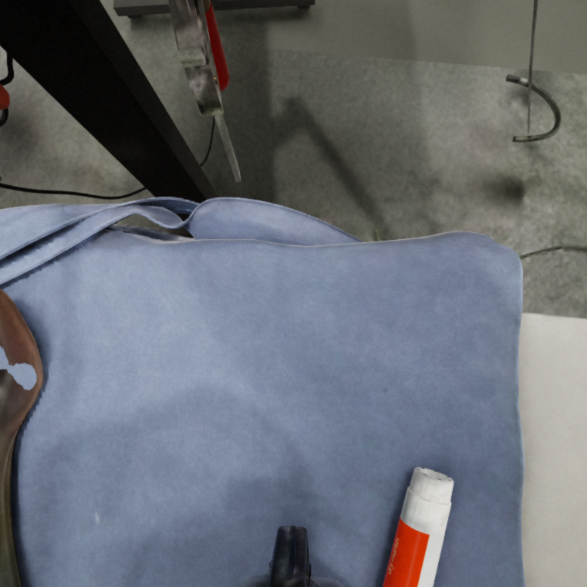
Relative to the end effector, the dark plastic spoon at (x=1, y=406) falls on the left.
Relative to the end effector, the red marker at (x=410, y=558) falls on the right.
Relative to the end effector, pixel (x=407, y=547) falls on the right.
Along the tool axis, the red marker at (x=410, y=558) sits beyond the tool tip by 0.8 cm.
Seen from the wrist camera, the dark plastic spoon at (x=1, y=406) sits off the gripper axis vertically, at 5.1 cm up.
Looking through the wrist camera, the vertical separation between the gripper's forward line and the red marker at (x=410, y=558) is 0.5 cm down.
